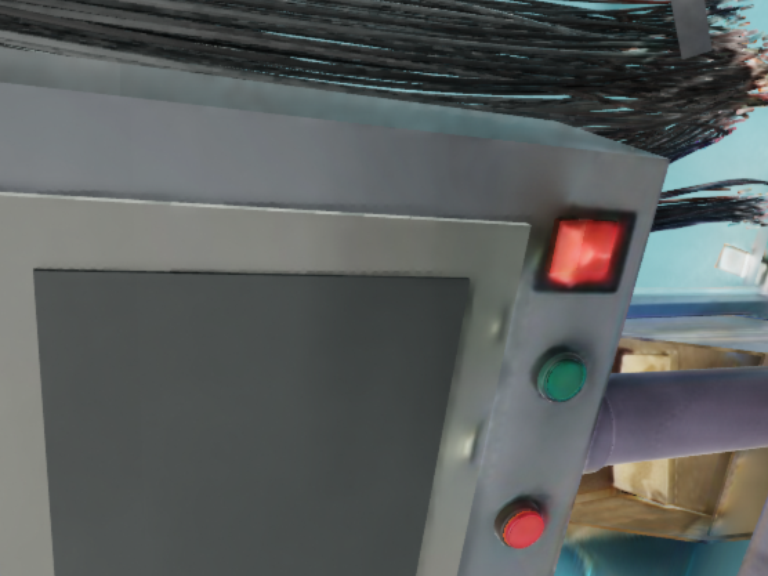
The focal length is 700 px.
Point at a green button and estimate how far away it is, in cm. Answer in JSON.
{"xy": [564, 380], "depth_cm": 22.8}
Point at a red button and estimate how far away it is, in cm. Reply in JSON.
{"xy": [529, 525], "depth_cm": 24.6}
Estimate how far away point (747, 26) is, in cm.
113.8
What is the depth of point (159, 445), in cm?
18.1
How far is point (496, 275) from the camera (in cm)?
20.2
